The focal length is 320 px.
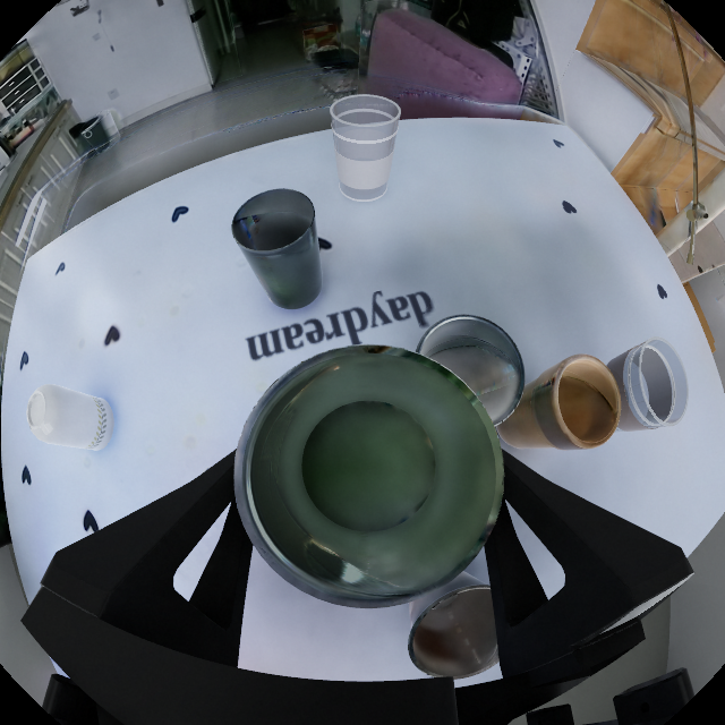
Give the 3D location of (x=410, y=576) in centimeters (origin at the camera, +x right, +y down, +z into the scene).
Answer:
(1.5, 6.5, 8.4)

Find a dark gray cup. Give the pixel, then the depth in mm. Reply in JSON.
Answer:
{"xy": [290, 247], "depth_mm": 229}

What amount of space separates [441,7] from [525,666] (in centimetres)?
128.0

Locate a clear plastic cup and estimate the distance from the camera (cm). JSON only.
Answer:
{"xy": [366, 119], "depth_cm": 31.1}

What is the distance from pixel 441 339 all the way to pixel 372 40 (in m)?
1.333

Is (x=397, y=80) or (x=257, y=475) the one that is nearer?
(x=257, y=475)

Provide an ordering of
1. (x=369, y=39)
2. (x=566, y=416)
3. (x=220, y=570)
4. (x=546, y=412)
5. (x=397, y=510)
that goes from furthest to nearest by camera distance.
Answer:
(x=369, y=39) → (x=566, y=416) → (x=546, y=412) → (x=397, y=510) → (x=220, y=570)

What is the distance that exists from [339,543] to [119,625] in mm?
100

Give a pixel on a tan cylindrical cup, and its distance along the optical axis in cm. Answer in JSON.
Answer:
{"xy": [587, 409], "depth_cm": 22.7}

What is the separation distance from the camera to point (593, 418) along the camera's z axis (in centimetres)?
21.6

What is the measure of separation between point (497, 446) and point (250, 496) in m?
0.071

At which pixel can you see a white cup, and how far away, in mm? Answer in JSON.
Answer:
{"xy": [66, 420], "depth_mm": 217}

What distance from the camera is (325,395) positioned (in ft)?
0.416

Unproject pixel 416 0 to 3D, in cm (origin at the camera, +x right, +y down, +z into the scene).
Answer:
(21.1, -142.1, 68.4)

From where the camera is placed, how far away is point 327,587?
0.077 m

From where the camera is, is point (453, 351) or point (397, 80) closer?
point (453, 351)

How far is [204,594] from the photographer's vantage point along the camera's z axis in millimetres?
72

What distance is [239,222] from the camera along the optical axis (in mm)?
245

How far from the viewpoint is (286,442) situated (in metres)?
0.121

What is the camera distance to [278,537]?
0.289 feet

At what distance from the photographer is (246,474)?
8.5 centimetres

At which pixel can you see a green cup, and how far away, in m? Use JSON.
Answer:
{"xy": [352, 469], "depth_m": 0.154}
